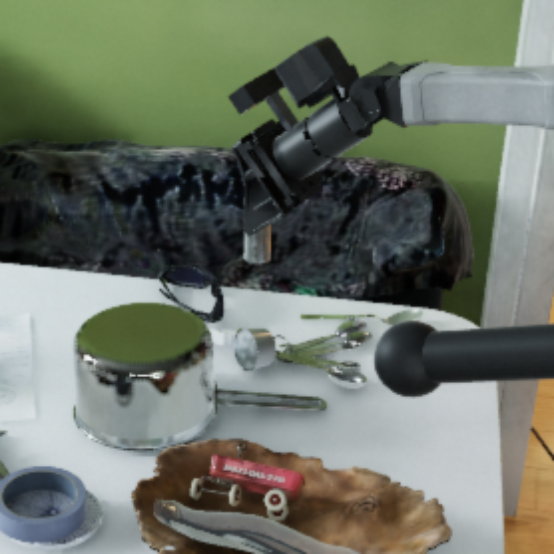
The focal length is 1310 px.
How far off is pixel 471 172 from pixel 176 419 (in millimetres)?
1010

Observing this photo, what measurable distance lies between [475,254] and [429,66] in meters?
1.022

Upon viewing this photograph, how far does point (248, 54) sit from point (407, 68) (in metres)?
0.908

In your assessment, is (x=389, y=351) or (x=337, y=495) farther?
(x=337, y=495)

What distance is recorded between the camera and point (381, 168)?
2197 millimetres

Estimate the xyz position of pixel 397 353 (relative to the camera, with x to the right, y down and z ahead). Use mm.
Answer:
(73, 47, 803)

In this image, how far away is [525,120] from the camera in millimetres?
1316

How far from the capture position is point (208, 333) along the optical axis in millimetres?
1506

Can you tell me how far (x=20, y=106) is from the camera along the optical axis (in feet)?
7.857

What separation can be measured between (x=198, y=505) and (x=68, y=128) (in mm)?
1193

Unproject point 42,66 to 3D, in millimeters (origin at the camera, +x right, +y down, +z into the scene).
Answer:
(-425, -381, 2353)

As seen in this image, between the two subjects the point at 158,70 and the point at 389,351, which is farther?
the point at 158,70

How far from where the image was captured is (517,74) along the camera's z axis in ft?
4.304

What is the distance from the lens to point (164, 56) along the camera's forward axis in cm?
230.7

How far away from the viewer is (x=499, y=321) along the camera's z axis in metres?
2.364

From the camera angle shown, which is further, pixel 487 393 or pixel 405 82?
pixel 487 393

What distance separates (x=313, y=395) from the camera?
1600mm
